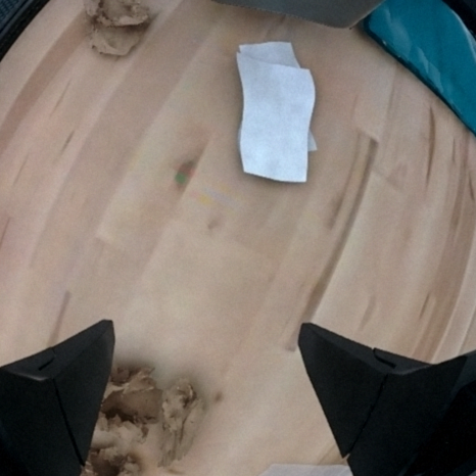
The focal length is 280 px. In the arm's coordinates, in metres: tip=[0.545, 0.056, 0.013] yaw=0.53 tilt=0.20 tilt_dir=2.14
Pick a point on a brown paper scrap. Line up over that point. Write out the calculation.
Brown paper scrap: at (128, 17)
Where the gripper would land: (199, 295)
Error right in the image ≈ -0.066 m
Error up in the image ≈ 0.216 m
Image right, in the arm's axes = (cos(yaw), sin(yaw)) = (cos(0.53), sin(0.53)) = (0.863, 0.506)
Image up, in the arm's axes = (-sin(yaw), cos(yaw)) = (-0.506, 0.863)
Move = error right * image right + error up * image up = -0.066 * (0.863, 0.506) + 0.216 * (-0.506, 0.863) = (-0.166, 0.153) m
New position = tip + move = (0.545, 0.056) + (-0.166, 0.153) = (0.379, 0.209) m
Length of the move = sqrt((-0.166)^2 + 0.153^2) = 0.226 m
Lined up to begin with (within 0.02 m)? 0.226 >= 0.02, so no
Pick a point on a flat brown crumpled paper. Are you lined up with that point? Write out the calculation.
Flat brown crumpled paper: at (186, 412)
Where the gripper would land: (199, 295)
Error right in the image ≈ -0.008 m
Error up in the image ≈ -0.083 m
Image right, in the arm's axes = (cos(yaw), sin(yaw)) = (cos(0.53), sin(0.53)) = (0.863, 0.506)
Image up, in the arm's axes = (-sin(yaw), cos(yaw)) = (-0.506, 0.863)
Move = error right * image right + error up * image up = -0.008 * (0.863, 0.506) + (-0.083) * (-0.506, 0.863) = (0.035, -0.076) m
New position = tip + move = (0.545, 0.056) + (0.035, -0.076) = (0.580, -0.020) m
Length of the move = sqrt(0.035^2 + (-0.076)^2) = 0.084 m
Lined up (within 0.02 m)? 0.084 >= 0.02, so no
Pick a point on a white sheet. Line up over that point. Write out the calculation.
White sheet: at (264, 126)
Where the gripper would land: (199, 295)
Error right in the image ≈ 0.044 m
Error up in the image ≈ 0.126 m
Image right, in the arm's axes = (cos(yaw), sin(yaw)) = (cos(0.53), sin(0.53)) = (0.863, 0.506)
Image up, in the arm's axes = (-sin(yaw), cos(yaw)) = (-0.506, 0.863)
Move = error right * image right + error up * image up = 0.044 * (0.863, 0.506) + 0.126 * (-0.506, 0.863) = (-0.026, 0.131) m
New position = tip + move = (0.545, 0.056) + (-0.026, 0.131) = (0.519, 0.187) m
Length of the move = sqrt((-0.026)^2 + 0.131^2) = 0.134 m
Lined up to begin with (within 0.02 m)? 0.134 >= 0.02, so no
